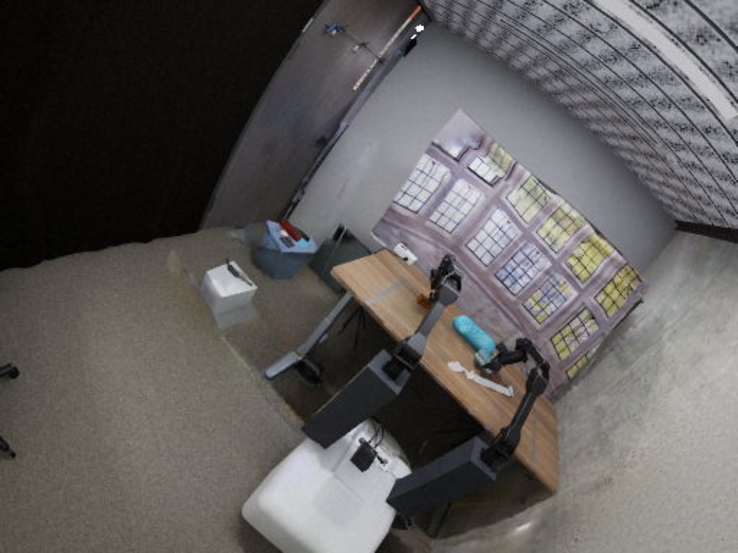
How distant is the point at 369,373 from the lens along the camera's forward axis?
1077mm

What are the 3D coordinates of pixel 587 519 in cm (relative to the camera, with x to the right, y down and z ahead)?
(84.0, 93.5, 83.5)

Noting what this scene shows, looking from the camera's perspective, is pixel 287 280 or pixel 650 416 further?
pixel 287 280

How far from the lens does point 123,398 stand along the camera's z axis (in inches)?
45.51

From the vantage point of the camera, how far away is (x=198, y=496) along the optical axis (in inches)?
42.05

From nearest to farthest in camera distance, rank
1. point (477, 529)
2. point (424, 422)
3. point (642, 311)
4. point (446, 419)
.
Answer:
1. point (477, 529)
2. point (642, 311)
3. point (424, 422)
4. point (446, 419)

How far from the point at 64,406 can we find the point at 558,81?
3.244 m

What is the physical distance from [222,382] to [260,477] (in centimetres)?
54.3

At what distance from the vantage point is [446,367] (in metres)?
1.351

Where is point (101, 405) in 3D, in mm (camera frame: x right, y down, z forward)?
(-1186, 572, 1056)

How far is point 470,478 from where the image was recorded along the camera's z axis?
101.5 centimetres

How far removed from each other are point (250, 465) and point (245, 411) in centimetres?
30.5

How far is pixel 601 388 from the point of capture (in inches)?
58.25

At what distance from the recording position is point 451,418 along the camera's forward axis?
2512 mm

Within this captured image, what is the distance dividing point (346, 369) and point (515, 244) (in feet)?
4.540

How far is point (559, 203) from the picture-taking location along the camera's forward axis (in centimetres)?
155.7

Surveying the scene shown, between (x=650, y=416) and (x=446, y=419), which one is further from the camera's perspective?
(x=446, y=419)
